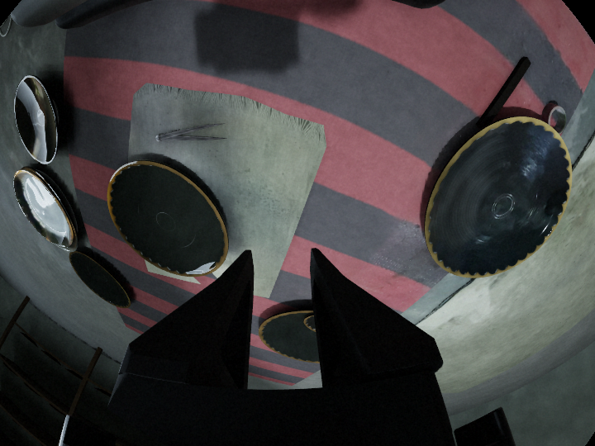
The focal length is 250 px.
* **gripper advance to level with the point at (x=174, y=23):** 0.285 metres
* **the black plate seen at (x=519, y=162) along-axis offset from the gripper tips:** 0.194 metres
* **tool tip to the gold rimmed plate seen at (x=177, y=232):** 0.439 metres
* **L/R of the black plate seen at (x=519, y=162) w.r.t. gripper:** right
